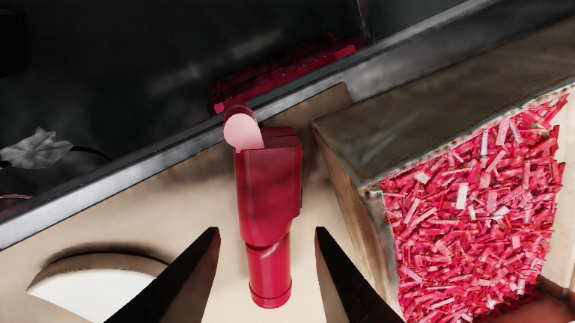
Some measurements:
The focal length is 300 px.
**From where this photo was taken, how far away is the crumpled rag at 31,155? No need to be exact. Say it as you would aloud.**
thirty-two centimetres

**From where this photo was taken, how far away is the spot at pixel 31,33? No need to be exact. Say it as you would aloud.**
seventy-six centimetres

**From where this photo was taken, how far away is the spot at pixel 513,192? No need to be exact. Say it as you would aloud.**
nineteen centimetres

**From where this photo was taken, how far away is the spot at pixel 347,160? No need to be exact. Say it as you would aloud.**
twelve centimetres

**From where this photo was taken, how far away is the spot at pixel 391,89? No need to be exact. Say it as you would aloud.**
sixteen centimetres

